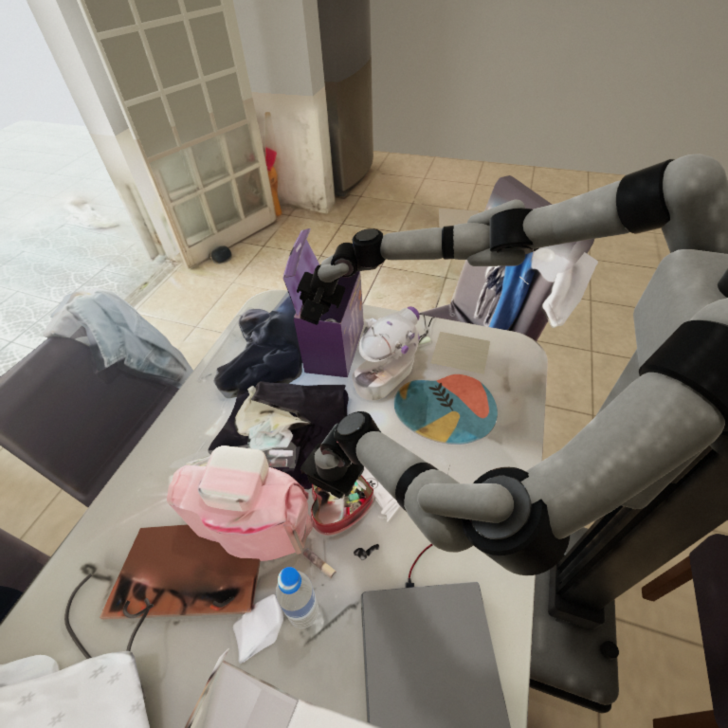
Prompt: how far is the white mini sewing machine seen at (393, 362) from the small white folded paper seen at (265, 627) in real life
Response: 62.0 cm

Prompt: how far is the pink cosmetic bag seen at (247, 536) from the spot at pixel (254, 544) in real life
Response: 3.8 cm

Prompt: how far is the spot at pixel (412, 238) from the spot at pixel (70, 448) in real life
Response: 92.3 cm

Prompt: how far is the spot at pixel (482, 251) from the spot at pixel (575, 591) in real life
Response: 94.1 cm

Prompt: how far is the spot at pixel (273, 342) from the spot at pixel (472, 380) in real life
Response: 51.6 cm

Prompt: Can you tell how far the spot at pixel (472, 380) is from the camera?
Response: 111.6 cm

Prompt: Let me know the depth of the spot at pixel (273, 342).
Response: 111.9 cm

